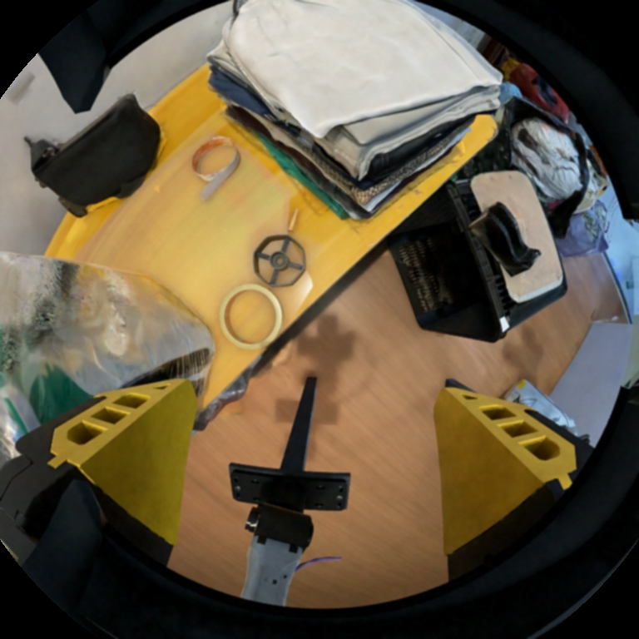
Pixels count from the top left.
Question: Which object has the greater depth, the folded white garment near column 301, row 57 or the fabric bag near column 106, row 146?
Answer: The fabric bag.

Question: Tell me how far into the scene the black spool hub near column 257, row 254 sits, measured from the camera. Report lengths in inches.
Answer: 14.3 inches.

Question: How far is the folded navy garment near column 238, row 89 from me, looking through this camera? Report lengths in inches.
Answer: 9.7 inches.

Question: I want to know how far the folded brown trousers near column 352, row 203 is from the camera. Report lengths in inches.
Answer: 12.8 inches.

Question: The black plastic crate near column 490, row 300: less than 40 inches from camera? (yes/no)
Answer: Yes.

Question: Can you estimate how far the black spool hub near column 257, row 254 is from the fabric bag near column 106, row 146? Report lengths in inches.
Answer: 13.5 inches.

